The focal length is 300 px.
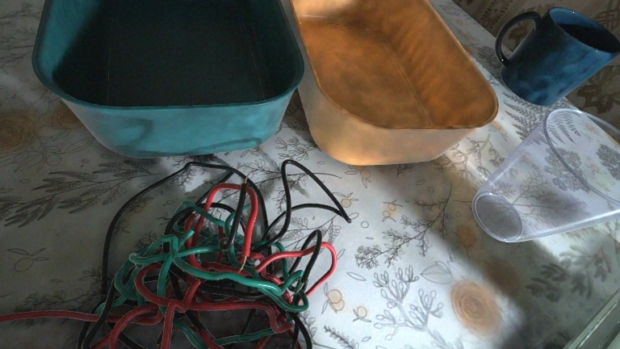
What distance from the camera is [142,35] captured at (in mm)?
291

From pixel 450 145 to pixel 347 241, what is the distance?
0.124 meters

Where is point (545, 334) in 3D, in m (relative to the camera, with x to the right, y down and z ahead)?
(0.173, 0.117, 0.220)

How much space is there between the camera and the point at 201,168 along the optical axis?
231 mm

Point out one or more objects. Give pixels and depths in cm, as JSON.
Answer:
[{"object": "dark blue mug", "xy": [563, 40], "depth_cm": 32.7}, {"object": "clear plastic container", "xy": [574, 155], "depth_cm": 23.6}, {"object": "green cable", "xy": [161, 279], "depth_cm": 13.5}, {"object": "red cable", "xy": [245, 304], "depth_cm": 14.3}, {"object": "black cable", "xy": [85, 339], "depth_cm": 14.0}]

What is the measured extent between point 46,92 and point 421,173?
0.322 metres

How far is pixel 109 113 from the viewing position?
168mm

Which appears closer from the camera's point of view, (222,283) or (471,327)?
(222,283)

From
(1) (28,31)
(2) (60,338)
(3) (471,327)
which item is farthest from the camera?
(1) (28,31)

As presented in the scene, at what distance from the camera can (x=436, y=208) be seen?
261 millimetres

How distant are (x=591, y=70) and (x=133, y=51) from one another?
484mm

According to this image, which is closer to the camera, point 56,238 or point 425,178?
point 56,238

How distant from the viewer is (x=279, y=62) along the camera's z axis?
25.8cm

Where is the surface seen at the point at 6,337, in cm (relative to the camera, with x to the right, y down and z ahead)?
(-15.6, 8.3, 15.4)

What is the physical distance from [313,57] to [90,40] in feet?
0.672

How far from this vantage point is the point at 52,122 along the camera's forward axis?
0.737 ft

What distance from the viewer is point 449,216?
25.9 cm

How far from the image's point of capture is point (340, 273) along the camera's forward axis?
0.211 meters
